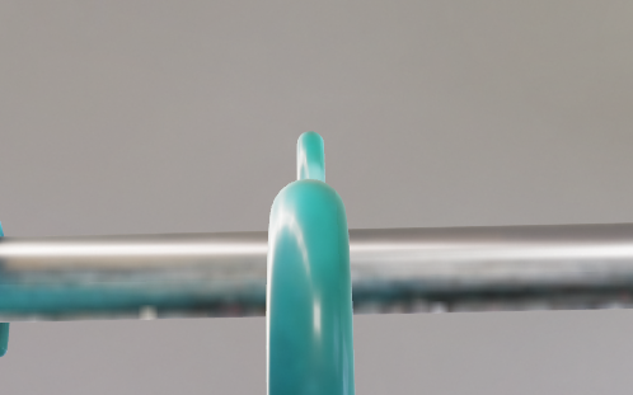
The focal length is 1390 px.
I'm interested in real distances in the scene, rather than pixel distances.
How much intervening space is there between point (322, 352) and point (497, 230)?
274 mm

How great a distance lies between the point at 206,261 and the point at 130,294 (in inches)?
0.93

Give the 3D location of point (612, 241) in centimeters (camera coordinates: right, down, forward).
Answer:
(8.5, 1.3, 39.6)

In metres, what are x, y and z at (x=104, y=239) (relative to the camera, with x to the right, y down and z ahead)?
(-0.061, 0.012, 0.404)

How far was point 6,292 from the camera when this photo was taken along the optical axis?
398 mm

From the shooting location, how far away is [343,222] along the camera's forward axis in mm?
144

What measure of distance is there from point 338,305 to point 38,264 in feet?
0.905

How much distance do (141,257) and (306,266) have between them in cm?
26.7

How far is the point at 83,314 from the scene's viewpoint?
1.320ft

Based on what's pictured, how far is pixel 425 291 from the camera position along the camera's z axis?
39.6cm

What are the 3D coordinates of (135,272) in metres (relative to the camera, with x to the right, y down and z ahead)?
(-0.052, 0.021, 0.397)

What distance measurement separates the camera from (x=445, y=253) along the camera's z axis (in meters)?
0.396

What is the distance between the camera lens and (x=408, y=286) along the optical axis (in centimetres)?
39.6

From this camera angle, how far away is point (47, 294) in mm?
398

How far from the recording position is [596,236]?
15.65 inches

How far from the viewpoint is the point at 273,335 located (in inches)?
5.30
